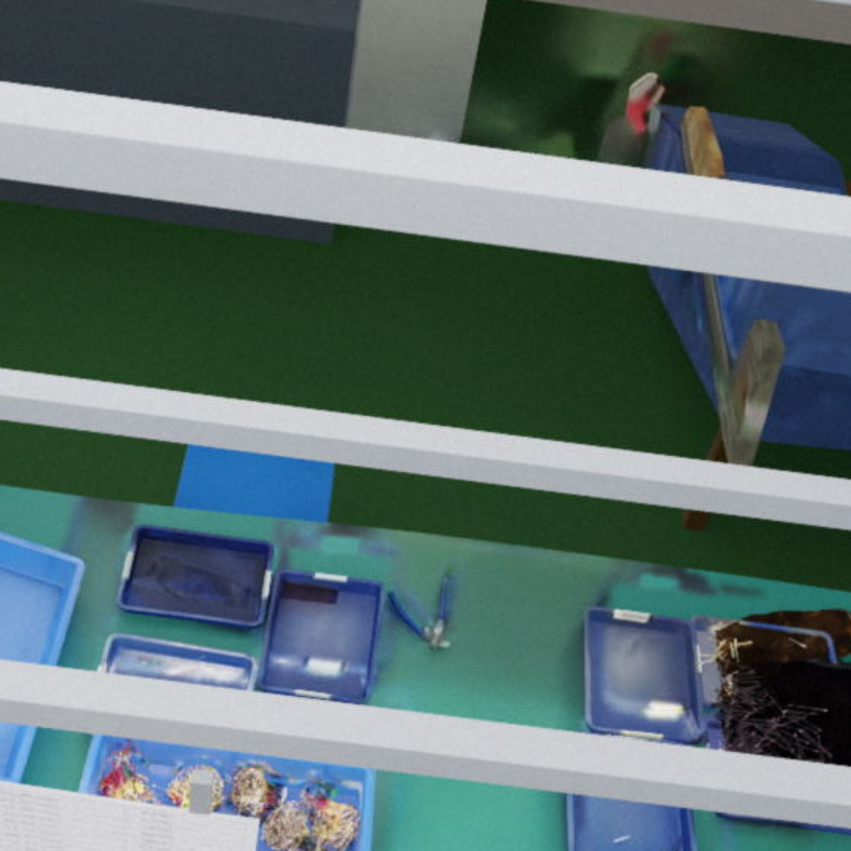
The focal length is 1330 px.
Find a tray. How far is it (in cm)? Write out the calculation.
Location: (289, 663)
Edge pixels: (266, 629), (378, 643)
Apparent size = sqrt((378 - 266)^2 + (643 - 629)^2) = 113 px
Actual size ≈ 16.3 cm
Distance = focal length * actual size / apparent size = 1330 * 16.3 / 113 = 191.8 cm
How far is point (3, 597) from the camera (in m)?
1.904
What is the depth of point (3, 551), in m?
1.906
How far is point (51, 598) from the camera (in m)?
1.934
